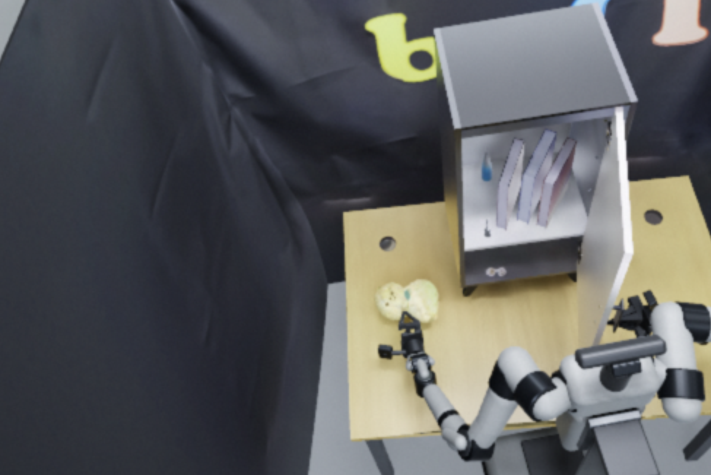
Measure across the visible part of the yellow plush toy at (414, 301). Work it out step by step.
True span ≈ 20.4 cm
Edge pixels: (374, 301), (437, 301)
Span in pixels = 437 - 374 = 63 px
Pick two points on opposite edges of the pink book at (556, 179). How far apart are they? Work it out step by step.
True span ≈ 25.8 cm
Edge pixels: (537, 220), (576, 141)
Span in pixels = sqrt((576 - 537)^2 + (220 - 141)^2) = 88 px
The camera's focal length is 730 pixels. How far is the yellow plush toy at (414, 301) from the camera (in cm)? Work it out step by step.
Distance = focal length * true span / span in pixels = 730 * 20.4 / 63 = 236.4 cm
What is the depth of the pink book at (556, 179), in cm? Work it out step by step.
Distance = focal length * true span / span in pixels = 730 * 25.8 / 88 = 214.0 cm
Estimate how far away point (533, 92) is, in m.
1.652
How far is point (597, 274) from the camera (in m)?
1.794
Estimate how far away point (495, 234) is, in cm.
214.5
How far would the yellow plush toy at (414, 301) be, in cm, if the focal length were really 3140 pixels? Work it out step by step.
Distance = focal length * true span / span in pixels = 3140 * 20.4 / 63 = 1016.8 cm
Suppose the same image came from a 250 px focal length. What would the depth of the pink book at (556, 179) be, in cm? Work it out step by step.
Distance = focal length * true span / span in pixels = 250 * 25.8 / 88 = 73.3 cm
